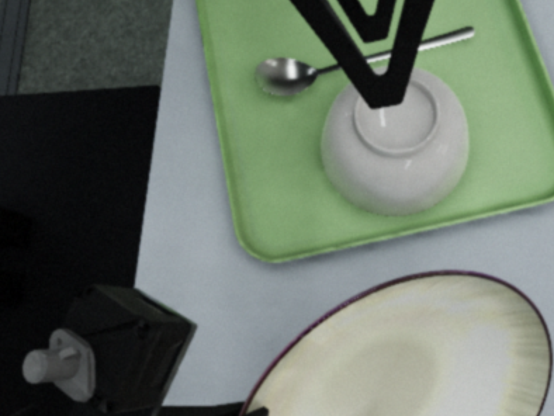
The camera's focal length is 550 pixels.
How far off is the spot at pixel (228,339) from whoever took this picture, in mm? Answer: about 426 millimeters
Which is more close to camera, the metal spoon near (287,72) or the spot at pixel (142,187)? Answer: the metal spoon near (287,72)
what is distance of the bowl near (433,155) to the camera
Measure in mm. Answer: about 372 millimeters
